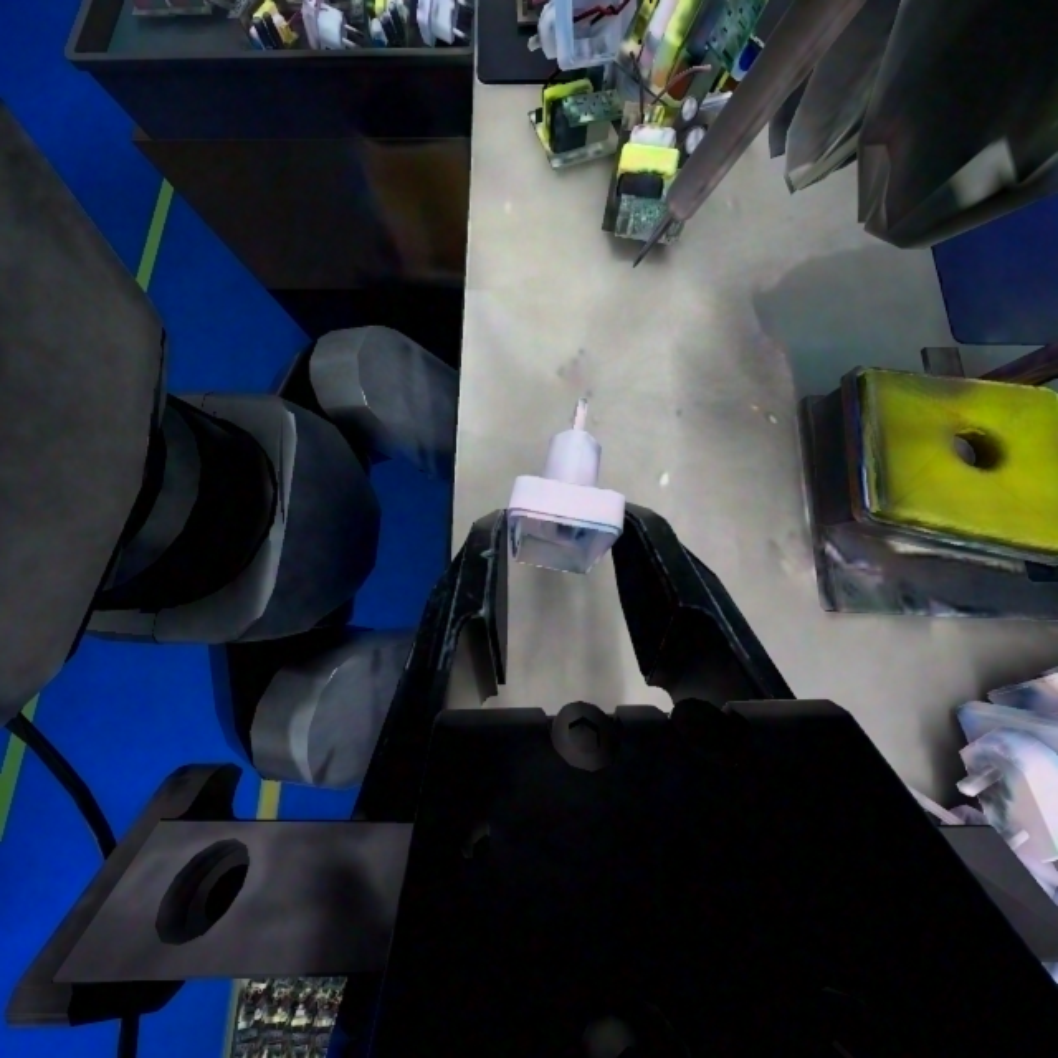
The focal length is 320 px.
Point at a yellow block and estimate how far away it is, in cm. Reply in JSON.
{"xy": [1009, 467], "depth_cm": 12.0}
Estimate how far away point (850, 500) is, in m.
0.130
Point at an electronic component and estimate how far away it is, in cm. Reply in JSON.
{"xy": [572, 138], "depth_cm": 18.3}
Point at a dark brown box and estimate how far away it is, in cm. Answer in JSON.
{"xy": [412, 217], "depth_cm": 44.6}
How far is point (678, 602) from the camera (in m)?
0.055
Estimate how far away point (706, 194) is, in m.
0.075
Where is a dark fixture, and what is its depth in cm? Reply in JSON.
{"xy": [888, 556], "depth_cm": 14.0}
